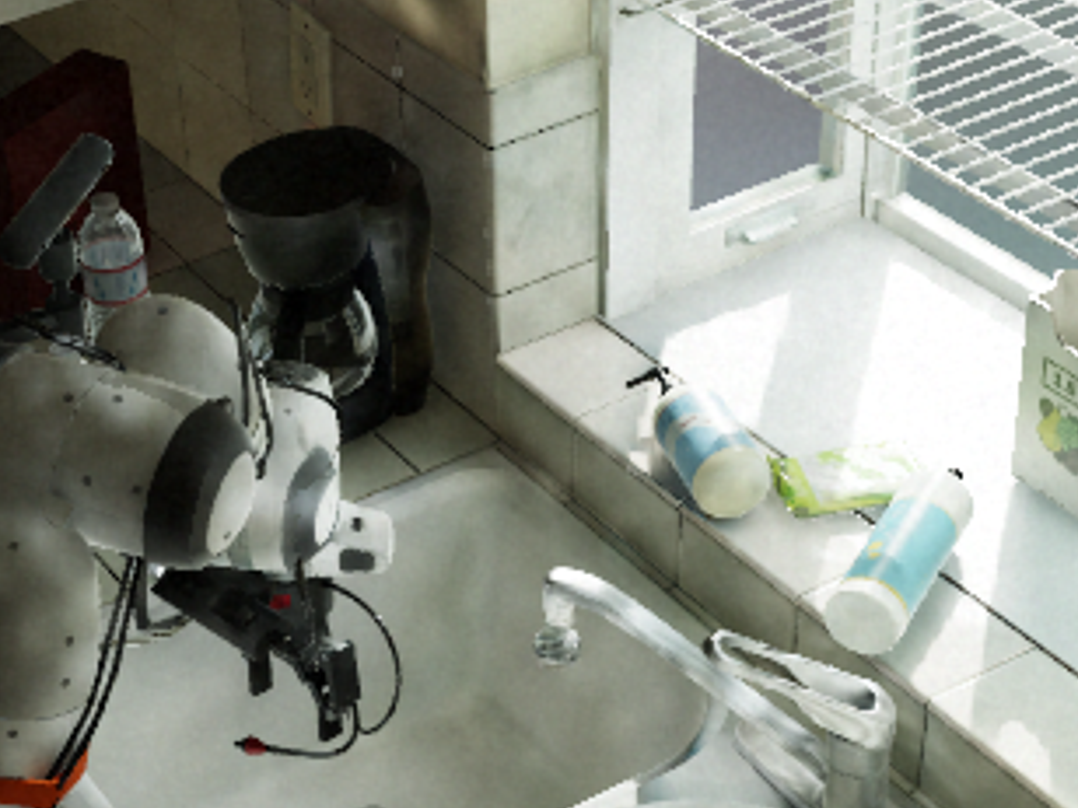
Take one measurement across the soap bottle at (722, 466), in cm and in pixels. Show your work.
Physical size ≈ 12.7 cm
Endpoints: (672, 389), (750, 510)
Size in pixels = √((750 - 672)² + (510 - 389)²) = 144 px
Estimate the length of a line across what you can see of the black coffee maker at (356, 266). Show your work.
Physical size ≈ 28.7 cm
Endpoints: (290, 133), (424, 401)
Size in pixels = √((424 - 290)² + (401 - 133)²) = 300 px
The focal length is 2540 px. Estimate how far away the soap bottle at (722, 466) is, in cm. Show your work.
Depth = focal length × physical size / size in pixels = 2540 × 12.7 / 144 = 224.0 cm
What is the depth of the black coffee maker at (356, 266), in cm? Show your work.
Depth = focal length × physical size / size in pixels = 2540 × 28.7 / 300 = 243.0 cm
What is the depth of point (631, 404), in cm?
227.1
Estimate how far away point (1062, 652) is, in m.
1.963
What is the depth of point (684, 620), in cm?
217.3
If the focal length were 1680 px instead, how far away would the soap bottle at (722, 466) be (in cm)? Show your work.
Depth = focal length × physical size / size in pixels = 1680 × 12.7 / 144 = 148.2 cm
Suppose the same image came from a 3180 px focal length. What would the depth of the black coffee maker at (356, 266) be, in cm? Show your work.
Depth = focal length × physical size / size in pixels = 3180 × 28.7 / 300 = 304.2 cm
